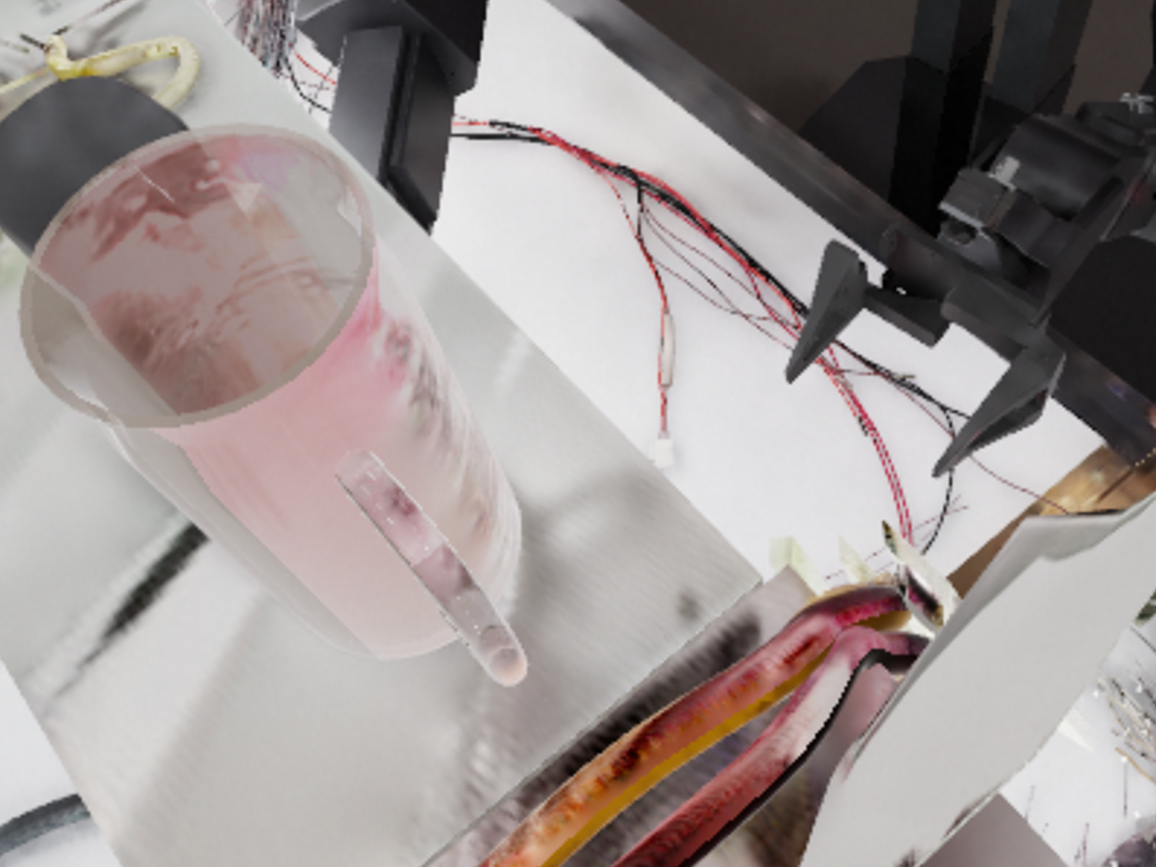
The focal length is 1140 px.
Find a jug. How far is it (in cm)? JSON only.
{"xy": [251, 420], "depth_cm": 25.8}
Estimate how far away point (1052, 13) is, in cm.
100.4
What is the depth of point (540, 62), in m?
1.00
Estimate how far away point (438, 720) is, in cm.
39.5
